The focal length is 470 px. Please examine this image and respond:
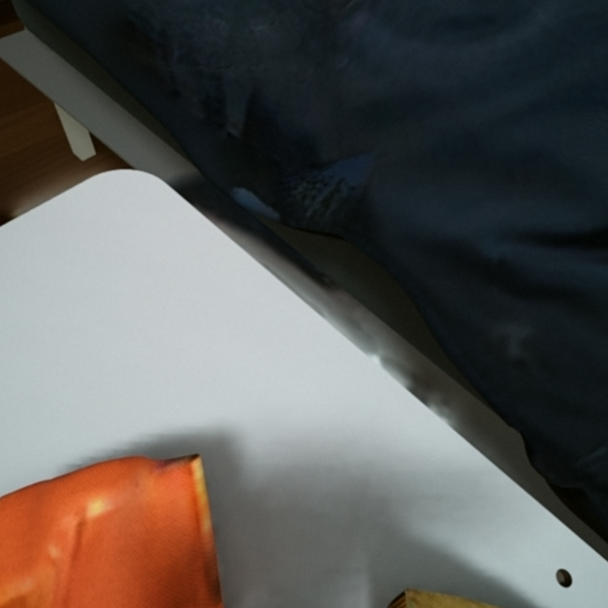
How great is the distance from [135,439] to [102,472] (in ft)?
0.203

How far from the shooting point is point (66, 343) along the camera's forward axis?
226 mm

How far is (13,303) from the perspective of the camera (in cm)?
23.4

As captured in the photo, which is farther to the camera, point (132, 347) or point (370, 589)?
point (132, 347)

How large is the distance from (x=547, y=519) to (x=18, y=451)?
0.771ft

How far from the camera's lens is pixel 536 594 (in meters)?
0.193

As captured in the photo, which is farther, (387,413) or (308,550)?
(387,413)

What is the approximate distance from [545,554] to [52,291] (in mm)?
263

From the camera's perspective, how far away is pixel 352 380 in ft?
0.766

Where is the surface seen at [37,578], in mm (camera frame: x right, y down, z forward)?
(-77, 79, 133)

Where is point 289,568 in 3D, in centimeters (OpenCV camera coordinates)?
(-0.6, 10.7, 18.7)

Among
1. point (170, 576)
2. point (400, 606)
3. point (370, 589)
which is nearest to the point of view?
point (170, 576)

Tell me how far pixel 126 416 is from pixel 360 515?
11.3cm

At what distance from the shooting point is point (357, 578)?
18.8cm

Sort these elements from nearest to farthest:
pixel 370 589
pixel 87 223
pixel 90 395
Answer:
pixel 370 589, pixel 90 395, pixel 87 223

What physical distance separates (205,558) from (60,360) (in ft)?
0.450

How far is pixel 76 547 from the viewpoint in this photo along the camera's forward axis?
0.435 feet

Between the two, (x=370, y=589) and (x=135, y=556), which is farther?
(x=370, y=589)

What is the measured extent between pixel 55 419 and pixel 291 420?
0.347ft

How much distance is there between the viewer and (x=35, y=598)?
5.09 inches

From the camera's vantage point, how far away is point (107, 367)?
222 mm

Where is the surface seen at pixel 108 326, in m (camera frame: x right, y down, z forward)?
(-0.098, 0.011, 0.233)

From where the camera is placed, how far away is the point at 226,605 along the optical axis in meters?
0.178
